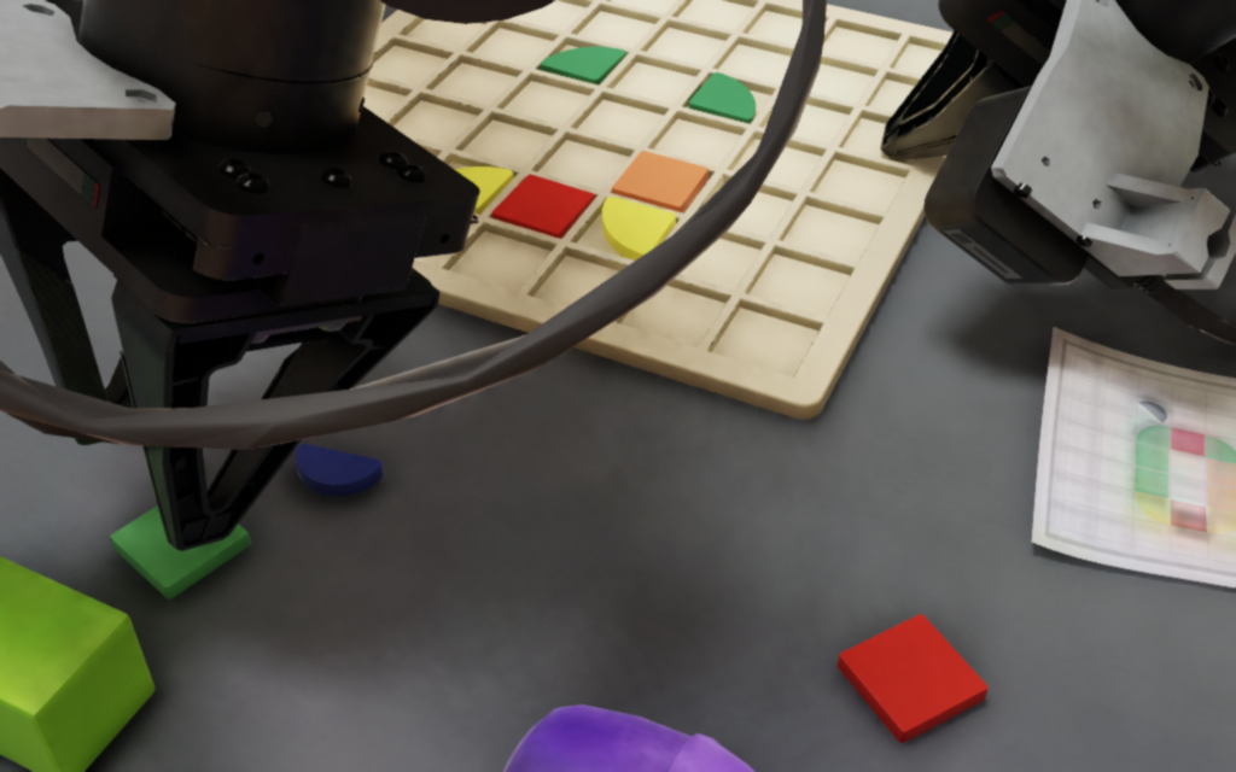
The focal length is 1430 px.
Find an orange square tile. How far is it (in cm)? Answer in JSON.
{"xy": [662, 186], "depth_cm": 47.3}
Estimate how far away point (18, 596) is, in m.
0.32
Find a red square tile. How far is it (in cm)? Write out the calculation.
Position in the image: (537, 212)
Opposite edges: (508, 195), (580, 216)
Span in pixels = √((580 − 508)² + (216 − 195)²) = 75 px
Real span ≈ 2.6 cm
Distance from the camera = focal length × real span / span in pixels = 1430 × 2.6 / 75 = 49.6 cm
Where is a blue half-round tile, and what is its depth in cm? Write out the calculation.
Position in the image: (332, 467)
Opposite edges: (295, 465), (376, 482)
Span in pixels = √((376 − 295)² + (482 − 465)²) = 83 px
Real span ≈ 2.2 cm
Distance from the camera = focal length × real span / span in pixels = 1430 × 2.2 / 83 = 37.9 cm
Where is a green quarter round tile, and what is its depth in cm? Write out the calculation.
Position in the image: (724, 104)
Opposite edges: (699, 89), (755, 104)
Span in pixels = √((755 − 699)² + (104 − 89)²) = 58 px
Real span ≈ 2.2 cm
Distance from the camera = focal length × real span / span in pixels = 1430 × 2.2 / 58 = 54.2 cm
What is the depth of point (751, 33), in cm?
55.9
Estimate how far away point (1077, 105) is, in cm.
37.5
